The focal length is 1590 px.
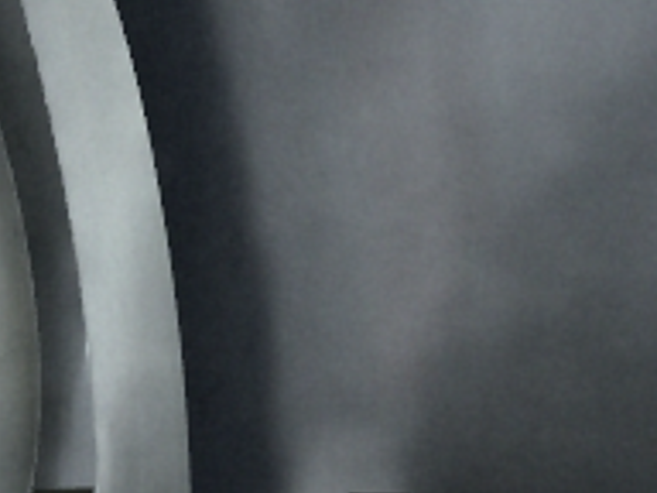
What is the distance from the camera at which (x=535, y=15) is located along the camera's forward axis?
128 millimetres

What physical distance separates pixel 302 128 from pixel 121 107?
0.067 feet

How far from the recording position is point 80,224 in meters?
0.149

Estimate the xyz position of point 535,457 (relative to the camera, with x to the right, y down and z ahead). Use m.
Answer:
(0.017, 0.018, 0.136)

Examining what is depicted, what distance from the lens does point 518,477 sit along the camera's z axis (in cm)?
13.8

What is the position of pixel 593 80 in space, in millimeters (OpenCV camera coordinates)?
(20, -13, 124)

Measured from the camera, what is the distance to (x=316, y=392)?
0.162 metres

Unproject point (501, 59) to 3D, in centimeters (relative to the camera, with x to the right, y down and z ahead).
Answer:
(1.4, -1.5, 13.2)

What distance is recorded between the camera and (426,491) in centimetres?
14.9

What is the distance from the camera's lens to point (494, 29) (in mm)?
132

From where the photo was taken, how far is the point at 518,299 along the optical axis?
135mm

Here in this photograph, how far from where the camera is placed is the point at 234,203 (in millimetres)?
169

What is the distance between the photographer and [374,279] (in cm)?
15.1

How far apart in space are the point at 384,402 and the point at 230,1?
0.146 ft

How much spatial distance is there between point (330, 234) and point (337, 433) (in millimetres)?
20
